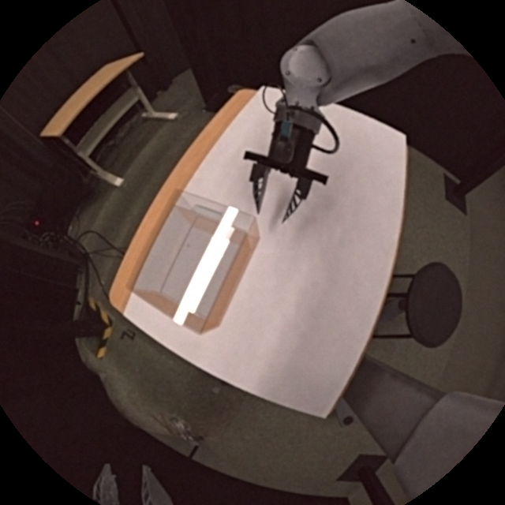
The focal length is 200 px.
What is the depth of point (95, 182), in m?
1.412
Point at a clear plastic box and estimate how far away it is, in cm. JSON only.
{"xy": [204, 285], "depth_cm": 28.0}
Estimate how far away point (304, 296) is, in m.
0.370
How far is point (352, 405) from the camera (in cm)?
31.8
